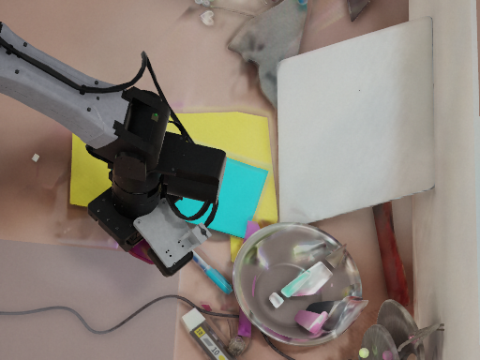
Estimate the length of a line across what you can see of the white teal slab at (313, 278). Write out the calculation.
Real span ≈ 6.6 cm
Edges: (288, 298), (327, 268)
Apparent span = √((327 − 288)² + (298 − 268)²) = 49 px
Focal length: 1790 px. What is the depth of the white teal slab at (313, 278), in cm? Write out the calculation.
Distance = focal length × real span / apparent span = 1790 × 6.6 / 49 = 241.1 cm
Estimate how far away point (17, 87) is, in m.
1.900
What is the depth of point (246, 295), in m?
2.291
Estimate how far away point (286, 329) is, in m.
2.305
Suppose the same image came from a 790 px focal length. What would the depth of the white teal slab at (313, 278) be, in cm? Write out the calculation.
Distance = focal length × real span / apparent span = 790 × 6.6 / 49 = 106.4 cm
